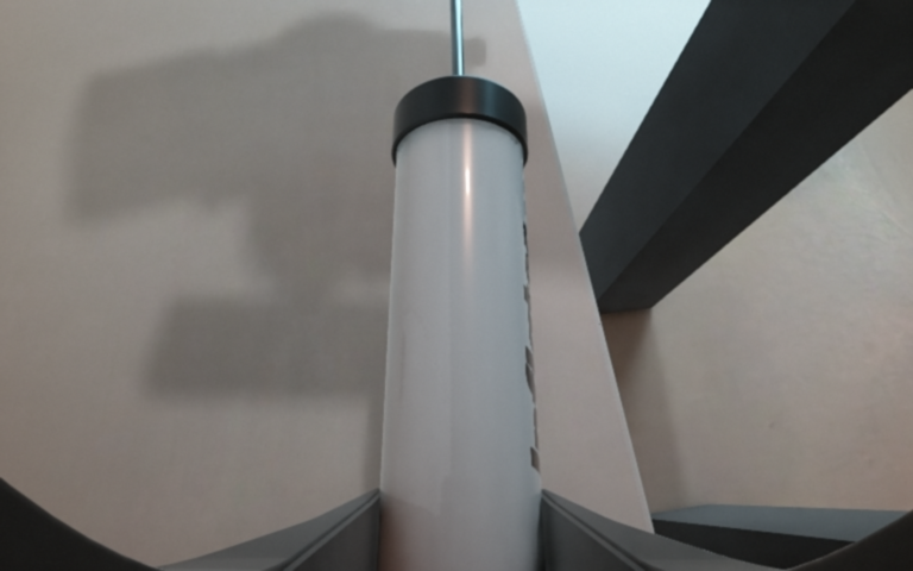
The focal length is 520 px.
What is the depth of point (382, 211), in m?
0.214
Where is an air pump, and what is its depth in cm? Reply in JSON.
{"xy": [433, 452], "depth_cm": 10.0}
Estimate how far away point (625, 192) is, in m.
0.763
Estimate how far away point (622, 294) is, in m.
0.917
